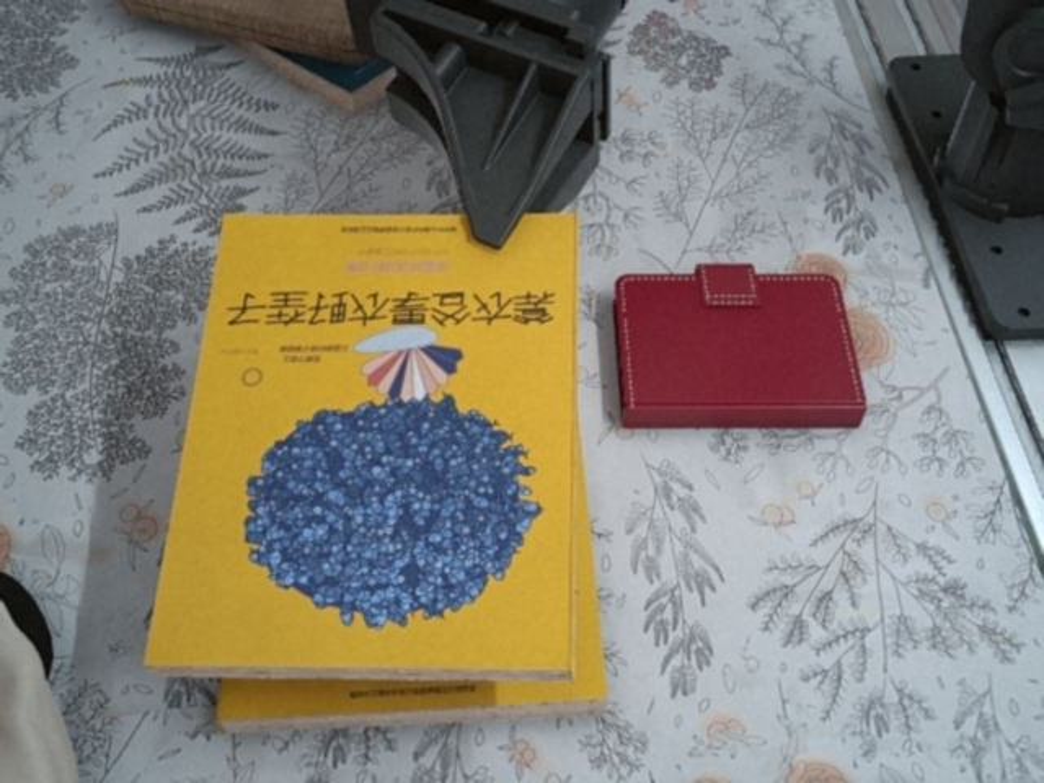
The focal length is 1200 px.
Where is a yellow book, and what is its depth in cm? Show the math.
Position in the image: (420, 390)
Edge pixels: (184, 441), (577, 447)
Apparent size = sqrt((577 - 184)^2 + (447 - 441)^2) = 393 px
Actual size: about 14.3 cm
Distance from the camera = focal length * actual size / apparent size = 1200 * 14.3 / 393 = 43.7 cm
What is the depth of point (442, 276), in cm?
46.5
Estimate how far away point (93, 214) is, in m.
0.605
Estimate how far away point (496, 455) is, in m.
0.426
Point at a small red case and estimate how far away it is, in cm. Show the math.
Position in the image: (682, 325)
Edge pixels: (615, 345), (854, 345)
Apparent size = 854 - 615 = 239 px
Actual size: about 10.8 cm
Distance from the camera = focal length * actual size / apparent size = 1200 * 10.8 / 239 = 54.2 cm
